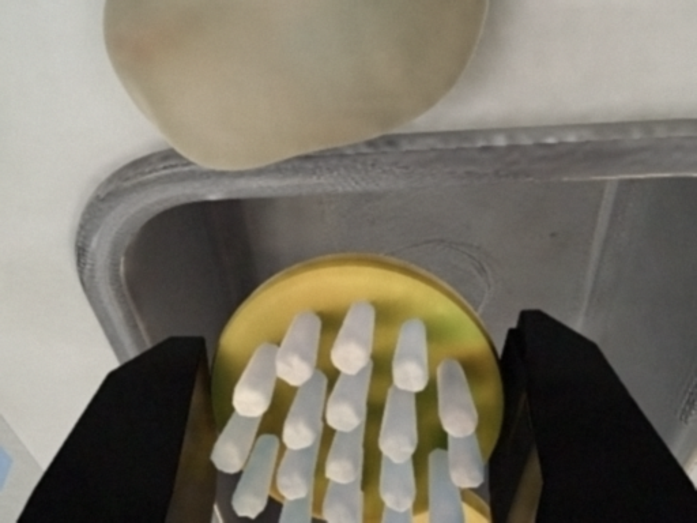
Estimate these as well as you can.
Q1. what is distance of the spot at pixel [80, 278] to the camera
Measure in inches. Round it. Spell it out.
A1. six inches

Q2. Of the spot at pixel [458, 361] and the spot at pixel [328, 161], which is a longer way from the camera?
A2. the spot at pixel [328, 161]

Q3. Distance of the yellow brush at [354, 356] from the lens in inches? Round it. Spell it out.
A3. three inches

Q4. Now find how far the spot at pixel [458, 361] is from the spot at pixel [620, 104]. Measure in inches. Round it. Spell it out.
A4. three inches

